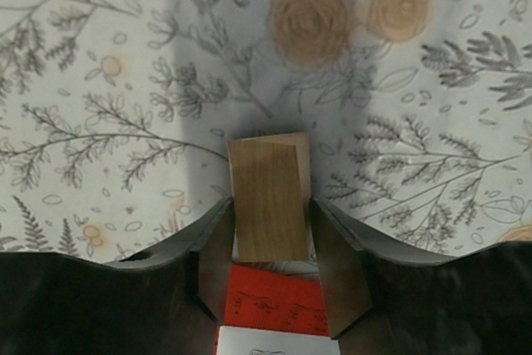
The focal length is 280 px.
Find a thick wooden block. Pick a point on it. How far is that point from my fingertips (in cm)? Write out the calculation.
Where the fingertips would meet: pixel (272, 192), depth ≈ 14.1 cm
Thick wooden block: pixel (266, 234), depth ≈ 13.6 cm
Ahead = object depth - fingertip depth = 13.6 - 14.1 = -0.5 cm
Right of the fingertips ≈ -0.2 cm
Down from the fingertips ≈ 2.0 cm
Distance = sqrt(ahead^2 + right^2 + down^2) = sqrt((-0.5)^2 + (-0.2)^2 + 2.0^2) = 2.1 cm
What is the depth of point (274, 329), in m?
0.181
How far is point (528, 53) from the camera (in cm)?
13.7
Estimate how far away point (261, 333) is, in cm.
18.1
